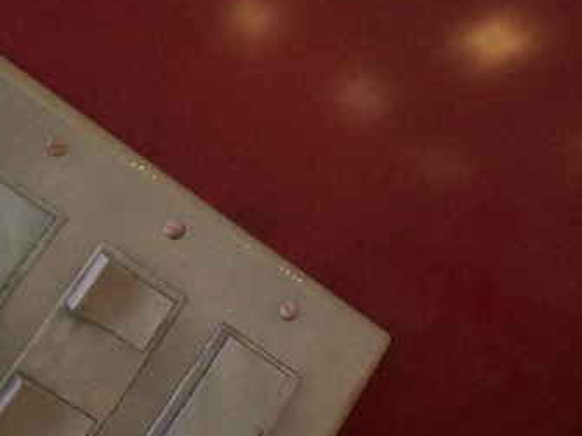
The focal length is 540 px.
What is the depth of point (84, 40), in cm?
18.1
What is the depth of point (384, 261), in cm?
19.7
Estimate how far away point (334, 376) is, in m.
0.18
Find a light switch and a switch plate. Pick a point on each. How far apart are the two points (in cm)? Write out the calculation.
Light switch: pixel (68, 365), depth ≈ 16.3 cm
Switch plate: pixel (238, 285), depth ≈ 17.7 cm
Offset in the image plane ≈ 5.6 cm
Depth offset = 17.7 - 16.3 = 1.4 cm
Total distance = √(offset in the image plane² + depth offset²) = √(5.6² + 1.4²) = 5.8 cm
